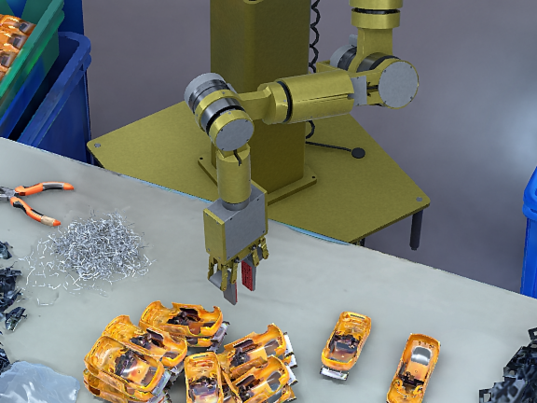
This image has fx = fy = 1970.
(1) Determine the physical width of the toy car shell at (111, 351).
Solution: 5 cm
